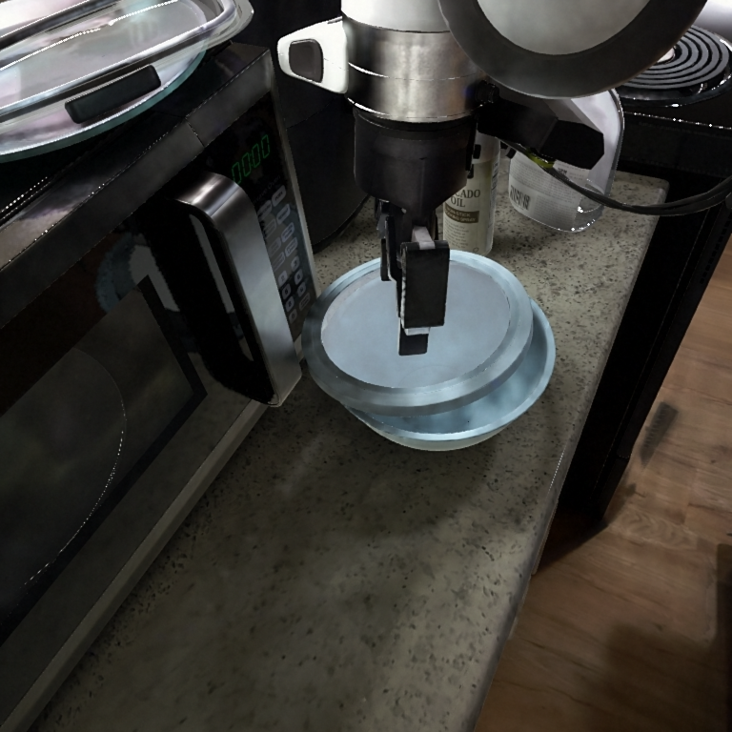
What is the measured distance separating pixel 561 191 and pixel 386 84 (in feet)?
1.22

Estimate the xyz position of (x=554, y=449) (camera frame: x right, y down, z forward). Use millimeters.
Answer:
(157, 69, 519)

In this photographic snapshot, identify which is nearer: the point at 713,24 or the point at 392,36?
the point at 392,36

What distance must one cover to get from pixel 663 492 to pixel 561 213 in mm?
976

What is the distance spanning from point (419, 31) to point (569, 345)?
0.35 m

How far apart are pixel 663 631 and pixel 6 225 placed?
1.33 metres

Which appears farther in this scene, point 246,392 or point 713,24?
point 713,24

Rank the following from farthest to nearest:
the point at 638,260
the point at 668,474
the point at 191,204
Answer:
the point at 668,474 > the point at 638,260 > the point at 191,204

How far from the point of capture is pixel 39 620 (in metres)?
0.38

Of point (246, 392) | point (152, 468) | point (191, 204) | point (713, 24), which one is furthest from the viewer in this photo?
point (713, 24)

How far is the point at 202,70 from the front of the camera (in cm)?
40.0

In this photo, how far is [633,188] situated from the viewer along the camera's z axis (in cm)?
72.3

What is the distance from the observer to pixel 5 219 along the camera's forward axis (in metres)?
0.32

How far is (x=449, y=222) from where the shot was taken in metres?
0.64

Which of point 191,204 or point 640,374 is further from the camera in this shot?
point 640,374

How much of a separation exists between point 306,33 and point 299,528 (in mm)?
349

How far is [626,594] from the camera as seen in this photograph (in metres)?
1.27

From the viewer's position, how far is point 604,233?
679 mm

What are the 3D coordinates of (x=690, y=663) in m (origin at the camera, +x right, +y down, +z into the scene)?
(0.615, 0.565, 1.183)

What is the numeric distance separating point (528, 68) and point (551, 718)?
4.016 ft

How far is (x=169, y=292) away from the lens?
0.39 metres

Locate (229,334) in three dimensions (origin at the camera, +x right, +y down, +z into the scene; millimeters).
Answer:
(-101, -24, 461)

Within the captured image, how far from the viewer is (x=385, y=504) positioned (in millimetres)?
502
